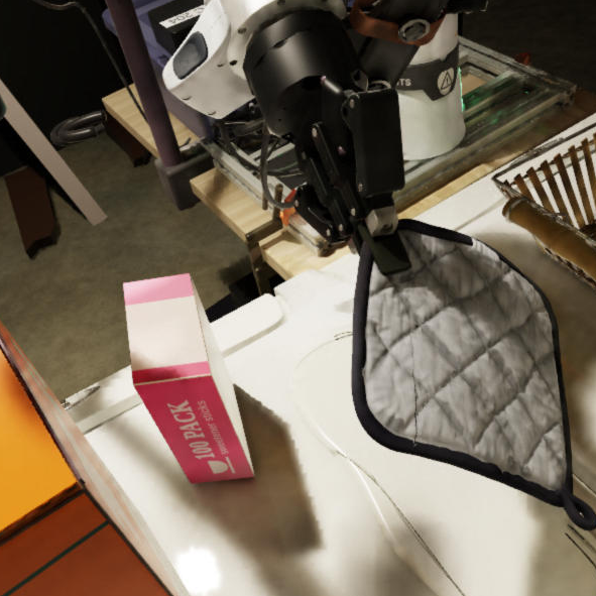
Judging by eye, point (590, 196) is 729 mm from the camera.
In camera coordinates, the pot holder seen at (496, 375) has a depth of 408 mm.
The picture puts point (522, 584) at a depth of 446 mm.
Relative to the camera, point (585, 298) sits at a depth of 627 mm.
